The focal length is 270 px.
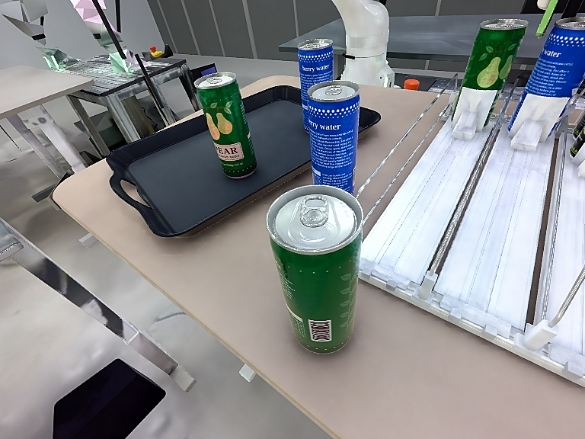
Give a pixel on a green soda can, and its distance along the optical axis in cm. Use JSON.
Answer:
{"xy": [312, 220], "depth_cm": 14.6}

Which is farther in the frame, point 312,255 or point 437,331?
point 437,331

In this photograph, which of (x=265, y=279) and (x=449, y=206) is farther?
(x=449, y=206)

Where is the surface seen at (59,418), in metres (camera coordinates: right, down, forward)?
(-0.713, 0.606, 0.832)

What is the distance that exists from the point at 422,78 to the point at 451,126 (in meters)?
0.67

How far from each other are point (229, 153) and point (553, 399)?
385 millimetres

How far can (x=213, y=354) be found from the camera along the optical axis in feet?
3.72

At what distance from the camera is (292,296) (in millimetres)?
166

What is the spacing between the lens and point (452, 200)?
12.33 inches

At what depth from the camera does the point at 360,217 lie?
0.14 metres

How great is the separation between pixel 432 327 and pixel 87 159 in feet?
6.40

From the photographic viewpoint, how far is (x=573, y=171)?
12.81 inches

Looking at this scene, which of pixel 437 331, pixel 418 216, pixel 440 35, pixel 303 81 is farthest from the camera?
pixel 440 35

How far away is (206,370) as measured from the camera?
3.588ft

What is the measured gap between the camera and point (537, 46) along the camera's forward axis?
82.7cm

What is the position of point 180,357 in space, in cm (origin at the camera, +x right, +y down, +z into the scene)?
(-46.8, 58.0, 114.3)

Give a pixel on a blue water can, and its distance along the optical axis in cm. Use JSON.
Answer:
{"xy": [559, 60], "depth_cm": 31.4}

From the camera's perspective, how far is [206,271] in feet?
0.96

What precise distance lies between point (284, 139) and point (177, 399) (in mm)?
1079
